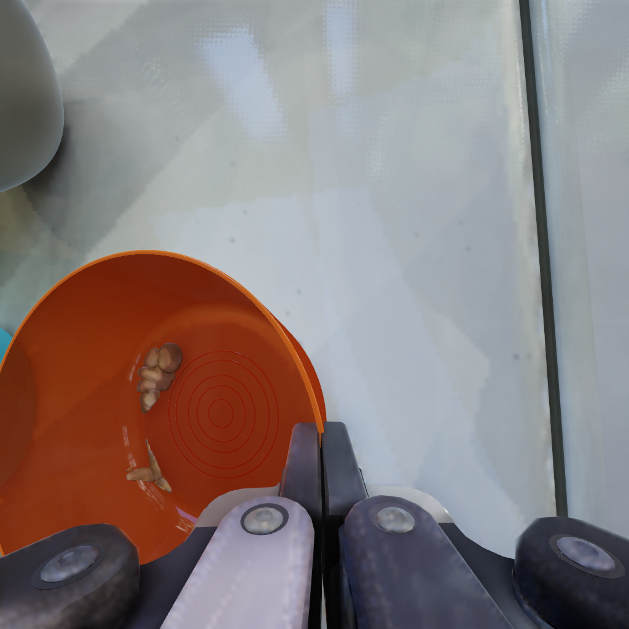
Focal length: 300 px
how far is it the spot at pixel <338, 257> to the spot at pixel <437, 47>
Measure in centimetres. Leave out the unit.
9.6
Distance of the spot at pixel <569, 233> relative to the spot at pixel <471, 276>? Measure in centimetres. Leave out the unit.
3.7
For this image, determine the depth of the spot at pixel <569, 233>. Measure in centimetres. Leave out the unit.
11.0
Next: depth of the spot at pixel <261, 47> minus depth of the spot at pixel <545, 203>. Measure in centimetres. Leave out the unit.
2.9
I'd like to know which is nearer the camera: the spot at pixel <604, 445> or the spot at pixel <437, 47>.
spot at pixel <604, 445>
